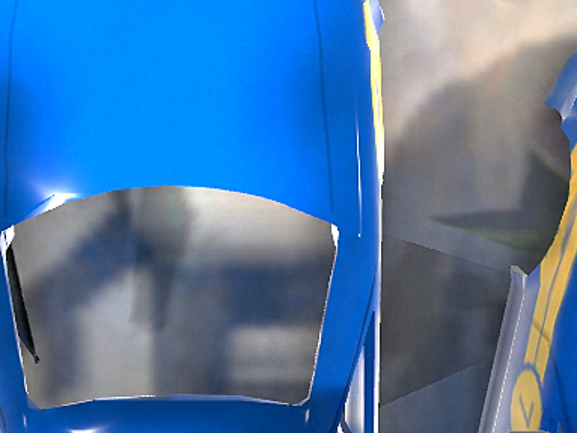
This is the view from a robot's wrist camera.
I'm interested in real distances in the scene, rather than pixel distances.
direct distance pixel (375, 313)–pixel (41, 118)	44 millimetres.
est. distance pixel (232, 163) to pixel (338, 267)	17 millimetres.
pixel (41, 118) depth estimate	127 millimetres.
camera depth of pixel (338, 267)	129 millimetres.
